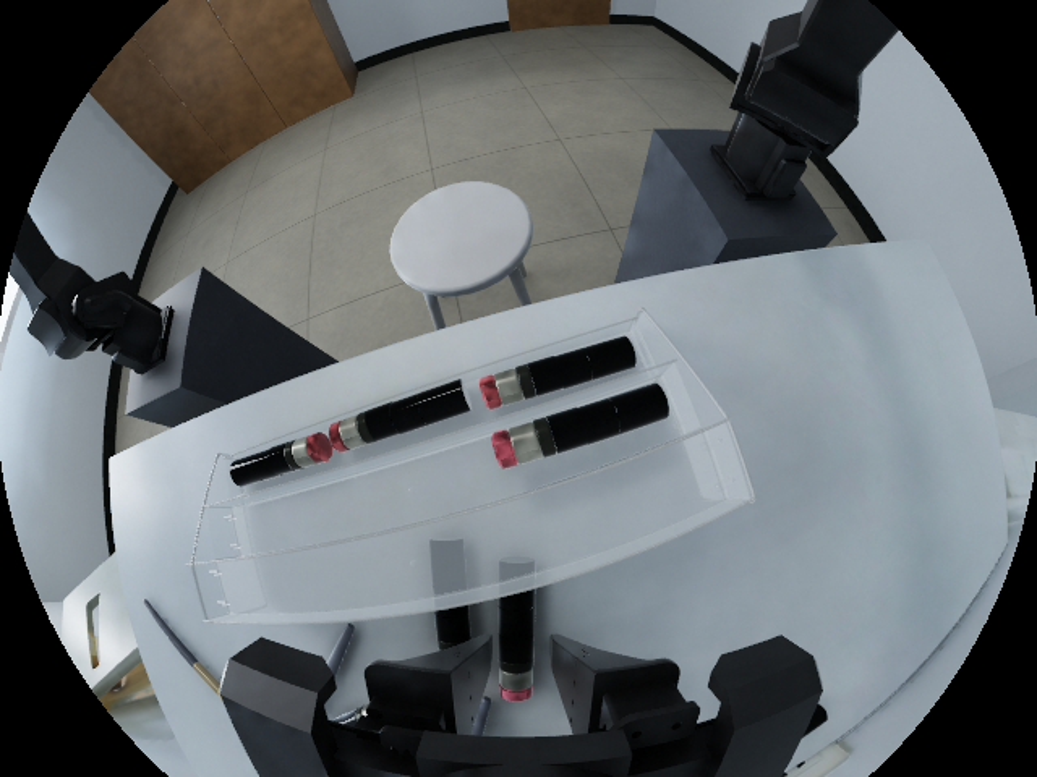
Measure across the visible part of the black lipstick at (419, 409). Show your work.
Real size ≈ 4.2 cm
Edge pixels: (392, 419), (468, 394)
Size in pixels = √((468 − 392)² + (419 − 394)²) = 80 px
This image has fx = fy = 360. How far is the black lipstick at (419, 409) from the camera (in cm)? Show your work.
Depth = focal length × real size ÷ size in pixels = 360 × 4.2 ÷ 80 = 18.9 cm
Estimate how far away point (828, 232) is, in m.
0.216
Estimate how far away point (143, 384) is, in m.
0.239
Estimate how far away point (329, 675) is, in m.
0.070
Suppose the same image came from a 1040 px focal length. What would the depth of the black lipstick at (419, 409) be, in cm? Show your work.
Depth = focal length × real size ÷ size in pixels = 1040 × 4.2 ÷ 80 = 54.6 cm
